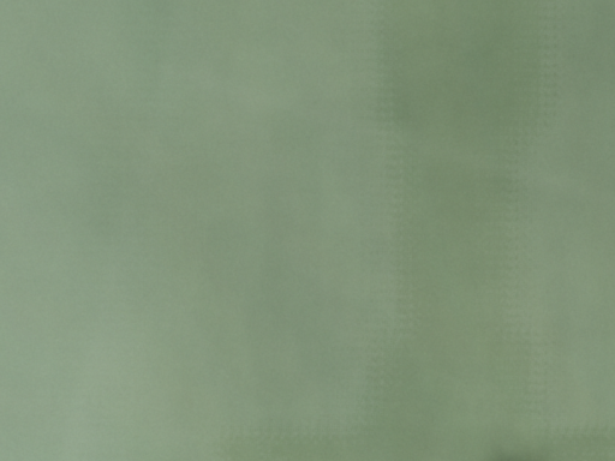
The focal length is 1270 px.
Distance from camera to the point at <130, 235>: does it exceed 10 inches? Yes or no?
no
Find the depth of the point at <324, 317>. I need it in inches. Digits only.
6.1
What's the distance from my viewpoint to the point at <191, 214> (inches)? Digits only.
6.2
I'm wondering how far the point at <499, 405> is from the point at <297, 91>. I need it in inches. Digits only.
1.8
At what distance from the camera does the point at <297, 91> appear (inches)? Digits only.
6.1
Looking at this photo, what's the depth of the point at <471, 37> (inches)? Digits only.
6.0
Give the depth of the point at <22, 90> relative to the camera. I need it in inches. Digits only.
6.3
